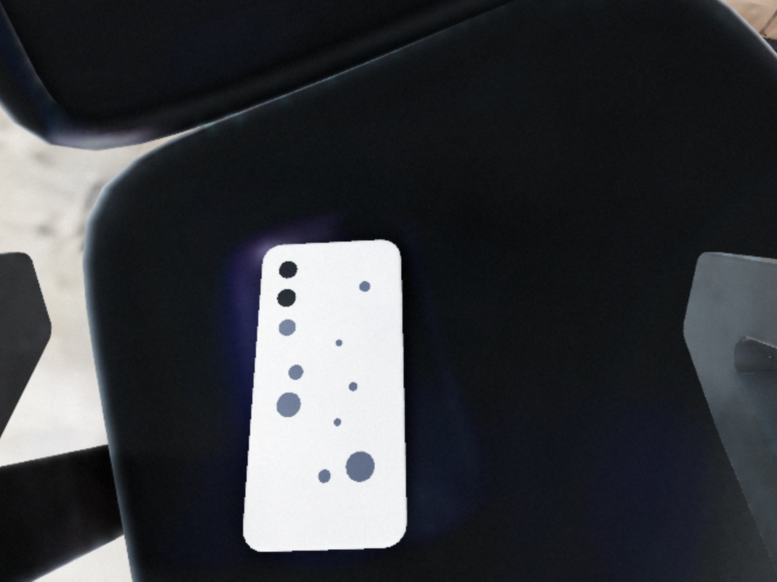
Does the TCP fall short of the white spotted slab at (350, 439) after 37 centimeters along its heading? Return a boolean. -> False
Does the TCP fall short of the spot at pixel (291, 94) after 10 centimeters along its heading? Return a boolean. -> True
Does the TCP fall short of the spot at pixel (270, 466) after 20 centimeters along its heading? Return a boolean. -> False
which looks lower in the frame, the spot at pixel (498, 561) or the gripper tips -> The spot at pixel (498, 561)
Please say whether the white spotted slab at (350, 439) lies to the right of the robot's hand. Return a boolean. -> False
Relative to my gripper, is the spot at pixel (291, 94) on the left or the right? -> left
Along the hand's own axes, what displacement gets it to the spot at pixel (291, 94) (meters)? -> left 0.082, down 0.042 and forward 0.357
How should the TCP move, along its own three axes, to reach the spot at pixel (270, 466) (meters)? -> left 0.067, down 0.188 and forward 0.154
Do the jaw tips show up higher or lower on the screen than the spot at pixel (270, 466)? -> Higher
